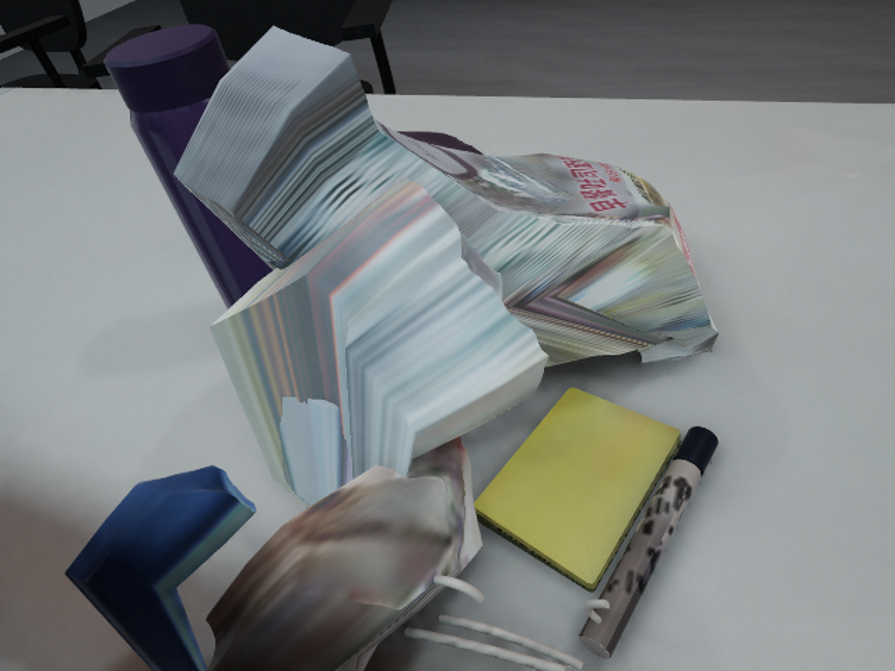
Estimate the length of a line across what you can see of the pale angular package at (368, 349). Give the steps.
Real size ≈ 9.5 cm
Endpoints: (306, 254), (434, 448)
Apparent size = √((434 - 306)² + (448 - 254)²) = 232 px
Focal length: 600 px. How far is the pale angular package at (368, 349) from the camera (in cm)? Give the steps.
Distance from the camera = focal length · real size / apparent size = 600 · 9.5 / 232 = 24.6 cm
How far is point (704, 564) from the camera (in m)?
0.281
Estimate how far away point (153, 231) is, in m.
0.599
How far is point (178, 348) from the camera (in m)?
0.457
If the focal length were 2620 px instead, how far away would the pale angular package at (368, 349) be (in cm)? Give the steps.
Distance from the camera = focal length · real size / apparent size = 2620 · 9.5 / 232 = 107.3 cm
